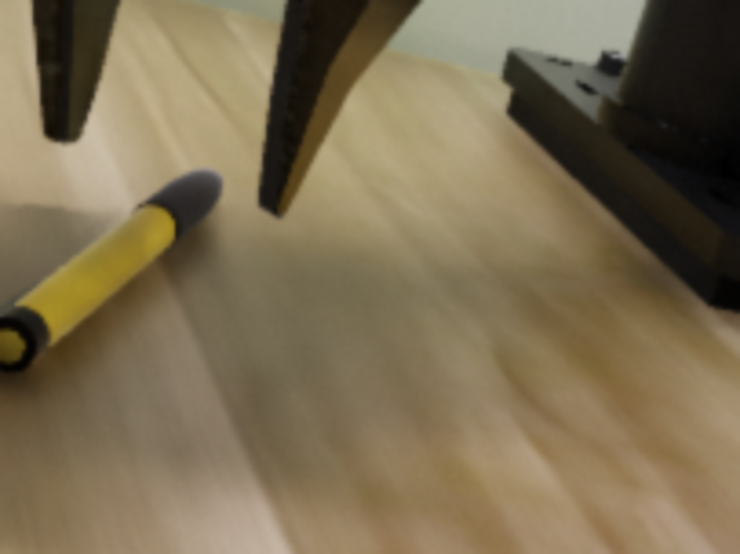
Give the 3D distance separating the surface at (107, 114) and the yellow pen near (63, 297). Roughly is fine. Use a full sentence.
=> The straight-line distance between the surface at (107, 114) and the yellow pen near (63, 297) is 18 cm.
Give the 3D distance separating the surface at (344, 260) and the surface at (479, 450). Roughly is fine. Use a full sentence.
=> The straight-line distance between the surface at (344, 260) and the surface at (479, 450) is 10 cm.
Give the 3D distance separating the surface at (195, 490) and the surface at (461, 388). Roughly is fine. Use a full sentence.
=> The straight-line distance between the surface at (195, 490) and the surface at (461, 388) is 10 cm.
